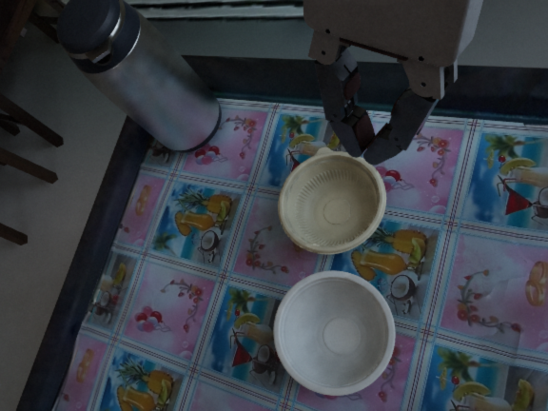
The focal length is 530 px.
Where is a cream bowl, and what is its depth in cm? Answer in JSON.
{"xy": [318, 187], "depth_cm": 78.3}
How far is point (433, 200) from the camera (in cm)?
71.2
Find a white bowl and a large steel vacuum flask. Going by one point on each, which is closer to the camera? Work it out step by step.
White bowl: pixel (337, 350), depth ≈ 70.0 cm
Large steel vacuum flask: pixel (185, 100), depth ≈ 80.3 cm
Comparison: 70.0 < 80.3
Closer: white bowl
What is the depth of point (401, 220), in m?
0.721
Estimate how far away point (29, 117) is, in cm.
193.0
